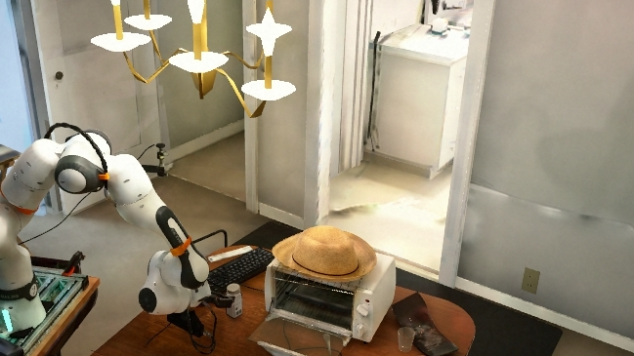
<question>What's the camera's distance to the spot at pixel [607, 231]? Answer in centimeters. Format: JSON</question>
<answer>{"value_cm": 320}</answer>
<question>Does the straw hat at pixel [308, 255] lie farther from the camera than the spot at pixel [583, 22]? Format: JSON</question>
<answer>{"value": false}</answer>
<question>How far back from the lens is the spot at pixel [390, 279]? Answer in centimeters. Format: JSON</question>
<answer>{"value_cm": 217}</answer>
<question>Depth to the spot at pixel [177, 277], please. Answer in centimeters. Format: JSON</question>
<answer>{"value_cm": 186}</answer>
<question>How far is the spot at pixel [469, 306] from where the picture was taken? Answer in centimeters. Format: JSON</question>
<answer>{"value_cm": 361}</answer>
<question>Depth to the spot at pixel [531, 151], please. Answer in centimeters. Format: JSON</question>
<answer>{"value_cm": 327}</answer>
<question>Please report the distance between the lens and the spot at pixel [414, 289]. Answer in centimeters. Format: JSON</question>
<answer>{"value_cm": 374}</answer>
